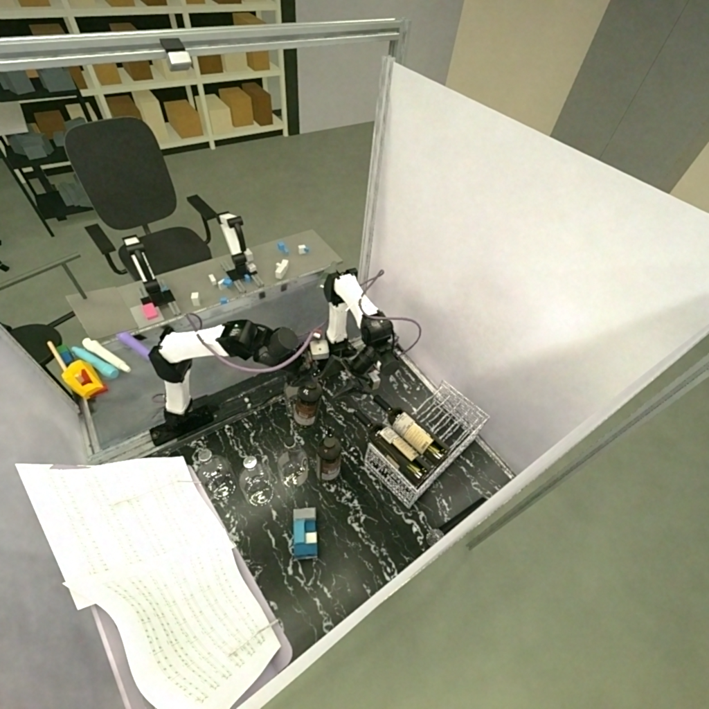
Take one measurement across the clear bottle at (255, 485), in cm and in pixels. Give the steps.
Physical size ≈ 8.9 cm
Endpoints: (242, 491), (272, 478)
Size in the image = √((272 - 242)² + (491 - 478)²) = 33 px
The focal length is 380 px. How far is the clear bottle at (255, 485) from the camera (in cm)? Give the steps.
Depth = focal length · physical size / size in the image = 380 · 8.9 / 33 = 102.5 cm
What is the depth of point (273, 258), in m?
1.966
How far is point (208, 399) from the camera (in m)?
1.380
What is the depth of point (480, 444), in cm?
135.1
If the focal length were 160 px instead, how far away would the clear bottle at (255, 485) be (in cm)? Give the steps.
Depth = focal length · physical size / size in the image = 160 · 8.9 / 33 = 43.2 cm
